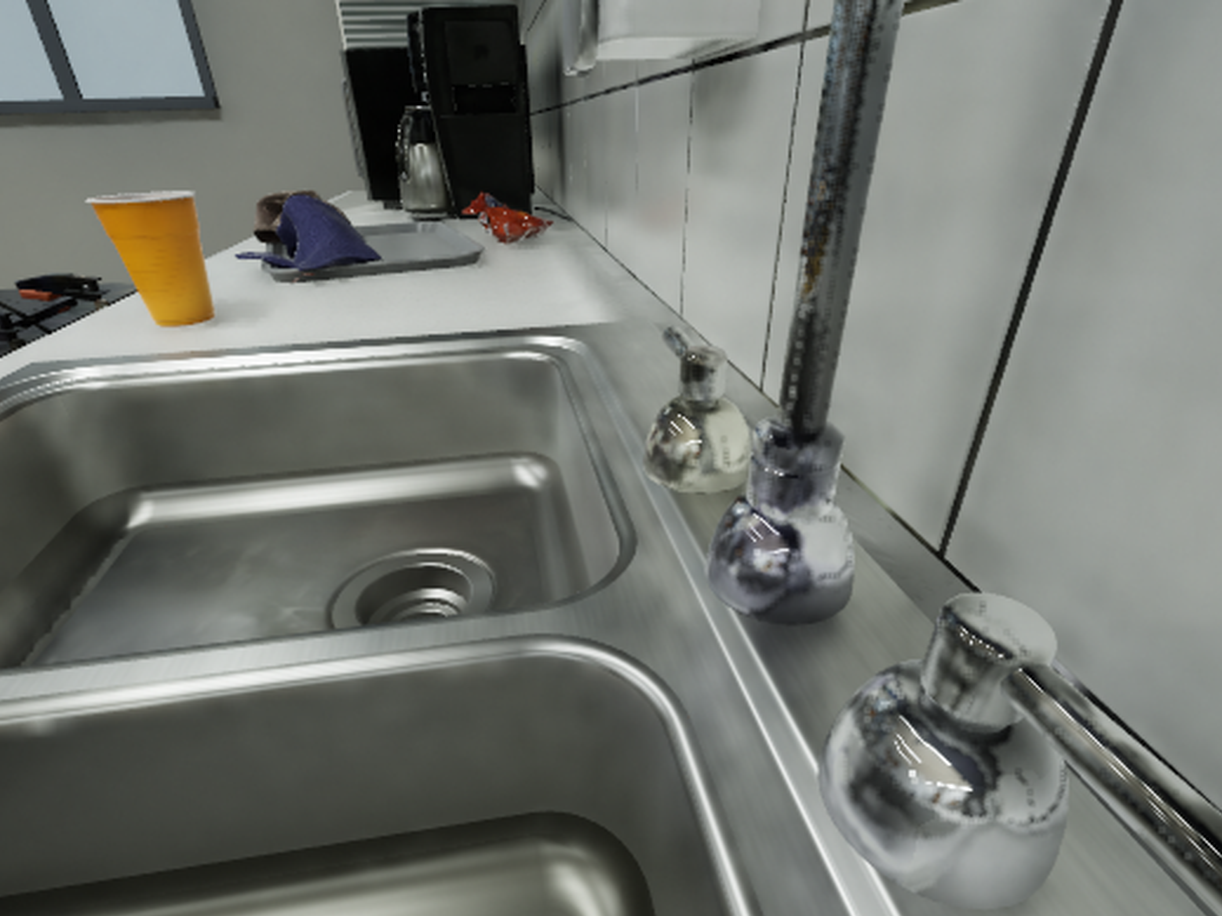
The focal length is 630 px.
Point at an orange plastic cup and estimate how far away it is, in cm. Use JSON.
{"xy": [161, 224], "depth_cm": 60.2}
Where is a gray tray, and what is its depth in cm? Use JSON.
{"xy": [441, 250], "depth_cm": 100.7}
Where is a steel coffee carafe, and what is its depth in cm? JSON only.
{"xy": [427, 175], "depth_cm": 133.3}
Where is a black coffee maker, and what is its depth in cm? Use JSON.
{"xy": [479, 85], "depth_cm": 124.7}
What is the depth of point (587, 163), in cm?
105.4
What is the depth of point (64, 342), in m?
0.615
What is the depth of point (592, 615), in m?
0.255
